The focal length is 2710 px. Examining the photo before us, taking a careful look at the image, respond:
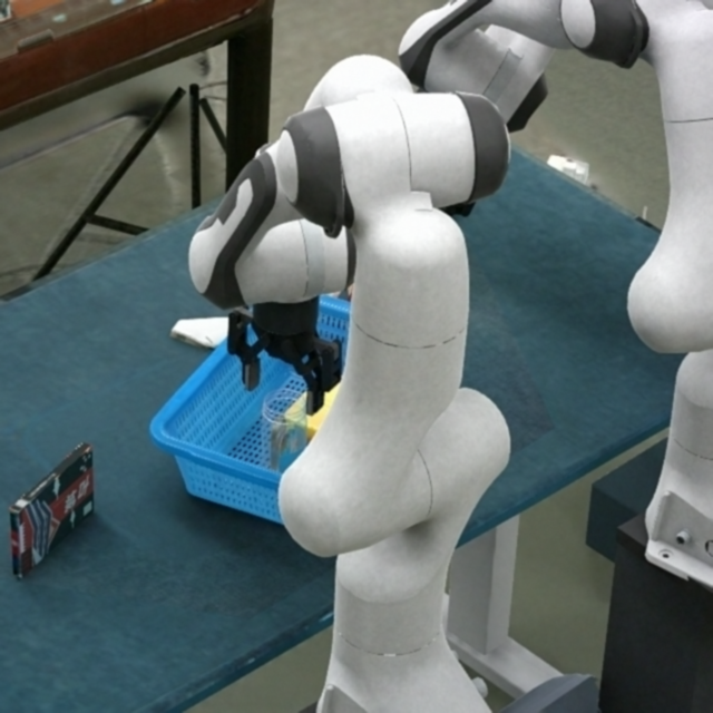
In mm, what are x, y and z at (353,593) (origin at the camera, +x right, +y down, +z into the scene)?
(-3, 235, 2698)

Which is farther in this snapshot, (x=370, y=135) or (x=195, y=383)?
(x=195, y=383)

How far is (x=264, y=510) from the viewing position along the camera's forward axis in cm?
311.3

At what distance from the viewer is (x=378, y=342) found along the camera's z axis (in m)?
2.502

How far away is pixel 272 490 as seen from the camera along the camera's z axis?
3075 millimetres

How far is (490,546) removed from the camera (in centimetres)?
386.7

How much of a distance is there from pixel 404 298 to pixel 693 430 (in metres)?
0.637

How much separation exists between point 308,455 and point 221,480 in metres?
0.529

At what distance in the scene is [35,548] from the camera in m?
3.038

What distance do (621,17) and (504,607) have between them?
131.3cm

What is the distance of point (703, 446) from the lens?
9.834ft

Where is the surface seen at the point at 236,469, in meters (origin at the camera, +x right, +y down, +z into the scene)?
(-0.135, 0.127, 3.047)

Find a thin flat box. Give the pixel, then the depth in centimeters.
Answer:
(68,482), 305.7 centimeters

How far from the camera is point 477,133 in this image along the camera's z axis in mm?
2493

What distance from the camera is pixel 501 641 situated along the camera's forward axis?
4002mm

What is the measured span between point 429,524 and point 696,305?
16.01 inches

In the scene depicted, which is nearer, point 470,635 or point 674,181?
point 674,181

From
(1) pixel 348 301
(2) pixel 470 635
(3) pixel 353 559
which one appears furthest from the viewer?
(2) pixel 470 635
